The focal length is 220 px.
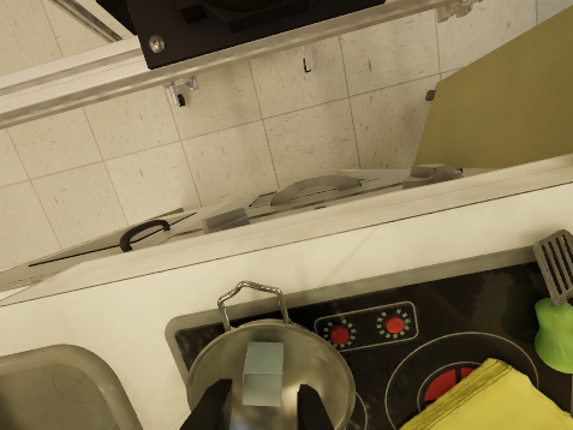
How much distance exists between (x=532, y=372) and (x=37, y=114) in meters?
0.389

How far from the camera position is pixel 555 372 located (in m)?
0.157

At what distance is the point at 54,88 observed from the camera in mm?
131

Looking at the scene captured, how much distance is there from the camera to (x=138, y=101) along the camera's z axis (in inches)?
29.47

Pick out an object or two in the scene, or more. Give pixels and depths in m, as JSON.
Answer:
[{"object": "light blue gray cube", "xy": [264, 356], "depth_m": 0.137}, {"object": "spatula", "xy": [561, 326], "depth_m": 0.131}]

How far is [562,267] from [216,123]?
0.835m

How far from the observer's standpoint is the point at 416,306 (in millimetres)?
146

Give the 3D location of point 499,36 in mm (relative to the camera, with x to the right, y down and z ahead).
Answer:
(680, -573, 713)

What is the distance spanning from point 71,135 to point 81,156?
0.079 meters

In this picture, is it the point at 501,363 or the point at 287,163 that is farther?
the point at 287,163

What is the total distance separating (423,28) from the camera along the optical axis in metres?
0.707

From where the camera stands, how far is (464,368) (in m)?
0.156

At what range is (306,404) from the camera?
10.7cm

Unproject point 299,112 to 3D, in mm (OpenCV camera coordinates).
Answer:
(43, -358, 757)

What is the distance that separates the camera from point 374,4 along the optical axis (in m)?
0.120

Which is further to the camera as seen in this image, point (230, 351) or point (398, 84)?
point (398, 84)

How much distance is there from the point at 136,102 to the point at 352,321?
0.952 metres

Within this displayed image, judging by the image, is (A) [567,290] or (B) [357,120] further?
(B) [357,120]
